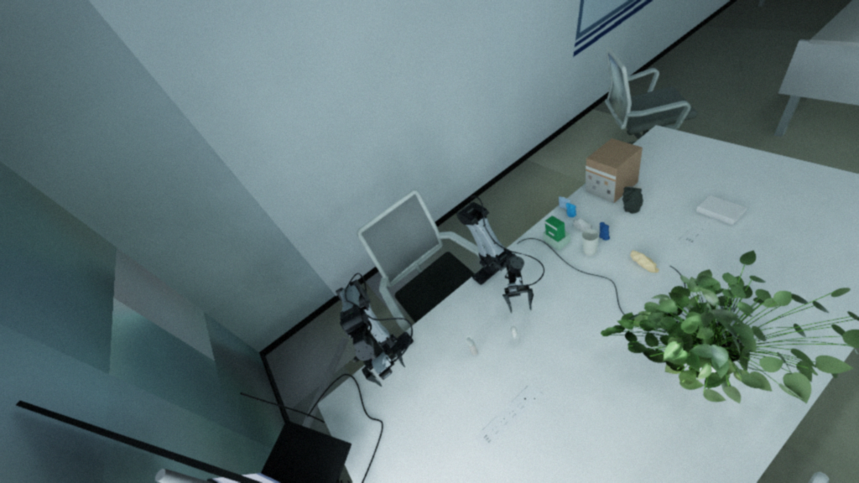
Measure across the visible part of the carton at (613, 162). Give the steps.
True size ~ 30.4 cm
Endpoints: (603, 199), (620, 141)
Size in pixels = sqrt((620 - 603)**2 + (199 - 141)**2) = 60 px
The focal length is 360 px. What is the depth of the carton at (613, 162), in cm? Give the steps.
Depth = focal length * true size / size in pixels = 360 * 30.4 / 60 = 182.4 cm
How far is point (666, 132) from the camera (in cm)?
214.2
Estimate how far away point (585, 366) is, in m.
1.391
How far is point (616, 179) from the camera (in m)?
1.787
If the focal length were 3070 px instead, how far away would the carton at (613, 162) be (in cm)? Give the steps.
Depth = focal length * true size / size in pixels = 3070 * 30.4 / 60 = 1555.5 cm
